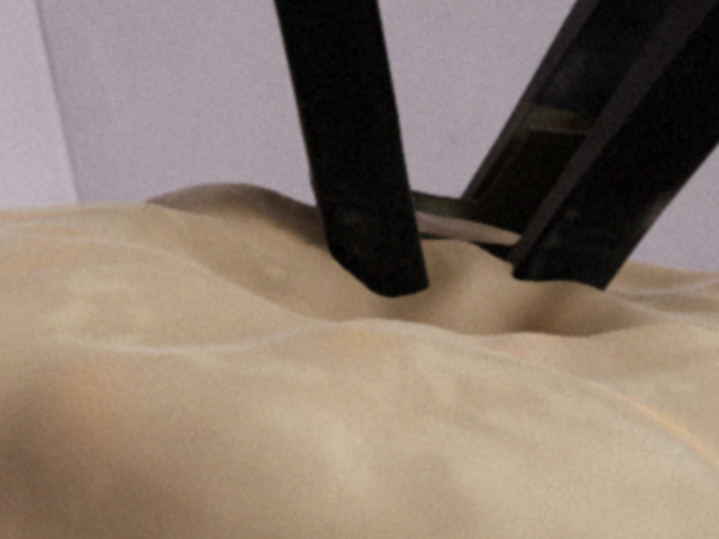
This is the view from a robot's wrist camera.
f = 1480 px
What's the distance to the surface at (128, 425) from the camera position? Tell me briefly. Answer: Around 100mm.
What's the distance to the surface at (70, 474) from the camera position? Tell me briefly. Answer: I'd say 102mm.
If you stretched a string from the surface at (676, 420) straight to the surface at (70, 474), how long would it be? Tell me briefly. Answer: I'd say 45mm.
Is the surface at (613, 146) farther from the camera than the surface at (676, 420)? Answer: yep
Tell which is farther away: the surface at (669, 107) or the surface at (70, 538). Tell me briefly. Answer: My answer is the surface at (669, 107).
